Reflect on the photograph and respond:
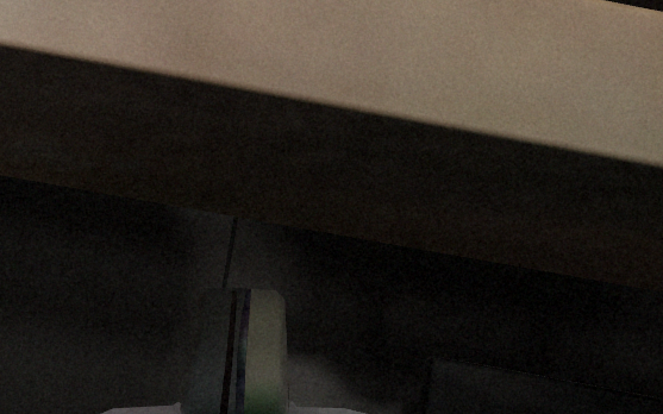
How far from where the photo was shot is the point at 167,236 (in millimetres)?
1023

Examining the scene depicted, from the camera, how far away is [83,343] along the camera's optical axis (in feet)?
3.30

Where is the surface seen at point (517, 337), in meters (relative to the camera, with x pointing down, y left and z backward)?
(0.097, -0.138, -1.053)

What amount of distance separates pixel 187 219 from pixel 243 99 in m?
0.87

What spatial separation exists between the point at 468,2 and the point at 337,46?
1.7 cm

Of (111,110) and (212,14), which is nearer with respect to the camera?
(212,14)

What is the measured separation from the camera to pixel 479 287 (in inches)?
41.47

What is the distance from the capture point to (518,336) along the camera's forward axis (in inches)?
41.46

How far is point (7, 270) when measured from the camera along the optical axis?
39.48 inches

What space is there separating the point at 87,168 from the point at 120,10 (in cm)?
7.9

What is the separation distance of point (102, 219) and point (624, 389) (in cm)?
40.7

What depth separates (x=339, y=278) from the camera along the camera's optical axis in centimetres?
103.8

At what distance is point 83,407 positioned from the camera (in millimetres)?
999

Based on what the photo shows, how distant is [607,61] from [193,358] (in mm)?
60

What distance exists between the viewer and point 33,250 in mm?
1007

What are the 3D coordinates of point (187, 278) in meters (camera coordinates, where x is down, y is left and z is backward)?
(0.052, 0.105, -1.021)

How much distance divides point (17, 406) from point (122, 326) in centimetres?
9.1

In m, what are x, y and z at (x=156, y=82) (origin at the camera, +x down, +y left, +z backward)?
(-0.014, 0.020, -0.161)

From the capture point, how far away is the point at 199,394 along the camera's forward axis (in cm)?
15.8
